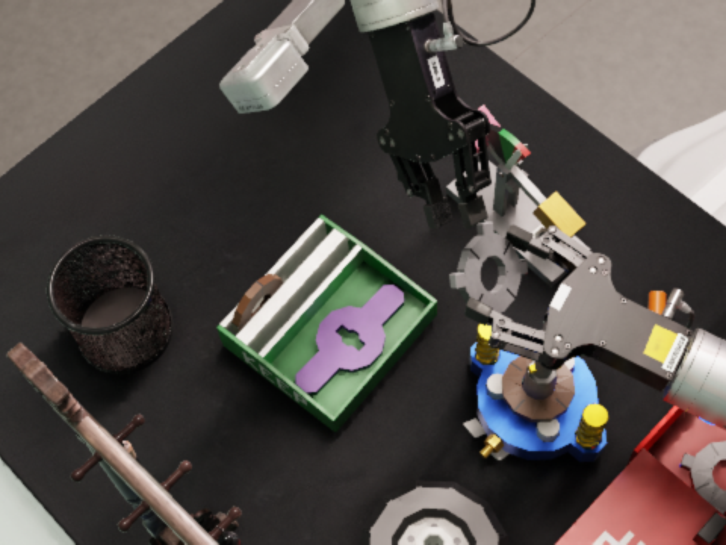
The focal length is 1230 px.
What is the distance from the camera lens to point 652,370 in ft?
2.819

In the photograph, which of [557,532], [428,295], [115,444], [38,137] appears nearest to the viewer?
[115,444]

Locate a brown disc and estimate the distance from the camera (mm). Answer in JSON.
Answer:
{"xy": [242, 314], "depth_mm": 1032}

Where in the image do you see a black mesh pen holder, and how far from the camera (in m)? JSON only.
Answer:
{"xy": [126, 321], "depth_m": 0.990}

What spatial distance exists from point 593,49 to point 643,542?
4.329 ft

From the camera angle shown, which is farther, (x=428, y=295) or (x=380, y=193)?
(x=380, y=193)

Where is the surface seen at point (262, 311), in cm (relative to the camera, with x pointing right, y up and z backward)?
(-8.6, -3.3, -105.0)

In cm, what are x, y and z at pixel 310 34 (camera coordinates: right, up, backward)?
(-3.3, 15.1, -77.7)

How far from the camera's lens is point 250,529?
1.007 metres

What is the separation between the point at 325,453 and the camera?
1033 mm

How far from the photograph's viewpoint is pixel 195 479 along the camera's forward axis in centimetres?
102.8

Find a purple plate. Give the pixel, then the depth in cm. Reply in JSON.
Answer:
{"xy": [360, 320], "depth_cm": 106.1}

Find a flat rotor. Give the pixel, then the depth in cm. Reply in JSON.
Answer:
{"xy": [507, 289], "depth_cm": 91.3}

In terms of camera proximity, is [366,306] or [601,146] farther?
[601,146]

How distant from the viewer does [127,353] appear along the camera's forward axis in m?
1.075

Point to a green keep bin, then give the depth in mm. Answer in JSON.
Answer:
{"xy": [304, 295], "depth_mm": 1075}

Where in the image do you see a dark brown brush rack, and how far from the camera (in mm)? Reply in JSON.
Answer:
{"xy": [127, 477], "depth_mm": 673}

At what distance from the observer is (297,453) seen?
3.393 ft

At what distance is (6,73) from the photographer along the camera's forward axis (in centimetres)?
214.4

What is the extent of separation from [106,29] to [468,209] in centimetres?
147.4

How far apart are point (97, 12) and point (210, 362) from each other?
129.2cm

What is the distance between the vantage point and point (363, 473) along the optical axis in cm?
102.4

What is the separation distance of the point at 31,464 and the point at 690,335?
21.80 inches
